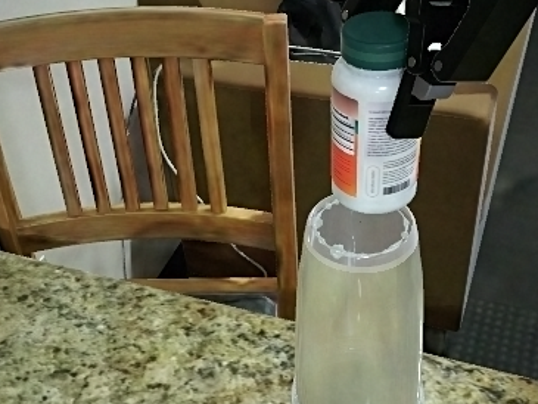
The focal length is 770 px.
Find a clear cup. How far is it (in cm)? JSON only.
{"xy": [378, 288], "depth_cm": 46.2}
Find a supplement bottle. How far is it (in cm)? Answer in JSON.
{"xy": [385, 179], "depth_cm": 42.4}
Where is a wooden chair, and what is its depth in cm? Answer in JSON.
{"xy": [8, 46], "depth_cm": 104.1}
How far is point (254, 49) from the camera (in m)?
1.002
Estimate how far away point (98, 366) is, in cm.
65.2
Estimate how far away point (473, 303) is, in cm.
196.2
